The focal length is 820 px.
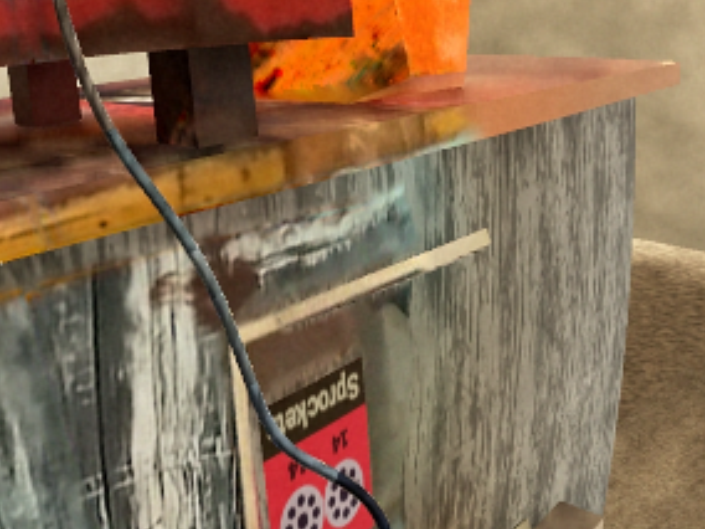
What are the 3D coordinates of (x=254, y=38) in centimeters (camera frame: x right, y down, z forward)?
(-3.2, -7.6, 26.5)

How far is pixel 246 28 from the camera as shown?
26.2cm

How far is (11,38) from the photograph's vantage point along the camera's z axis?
0.203 m

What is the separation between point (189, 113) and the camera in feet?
0.980

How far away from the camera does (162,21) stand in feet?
0.780

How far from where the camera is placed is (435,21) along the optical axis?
1.255ft

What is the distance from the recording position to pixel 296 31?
278mm

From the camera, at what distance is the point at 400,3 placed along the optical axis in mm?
363

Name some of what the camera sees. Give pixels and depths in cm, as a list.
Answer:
- wire (383, 527): 21.9 cm

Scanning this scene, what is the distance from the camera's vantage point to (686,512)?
4.629ft
